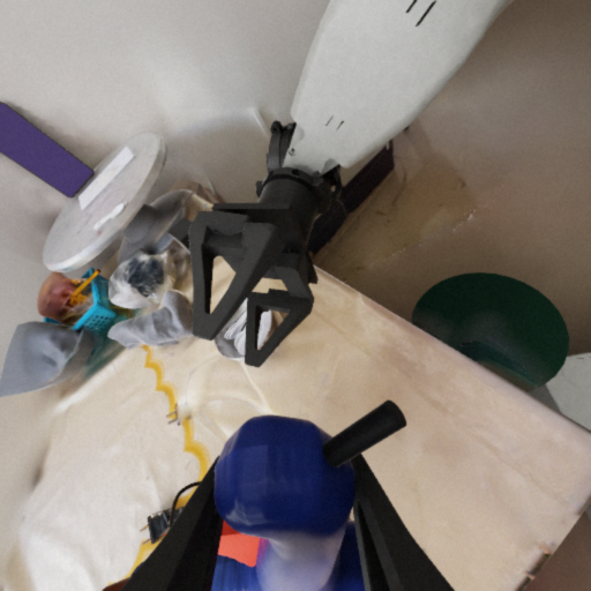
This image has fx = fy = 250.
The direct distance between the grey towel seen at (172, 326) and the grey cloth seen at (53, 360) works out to 26.9 cm.
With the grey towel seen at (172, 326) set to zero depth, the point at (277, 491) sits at -34.7 cm.
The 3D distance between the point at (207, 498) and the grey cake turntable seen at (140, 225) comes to 61.0 cm.
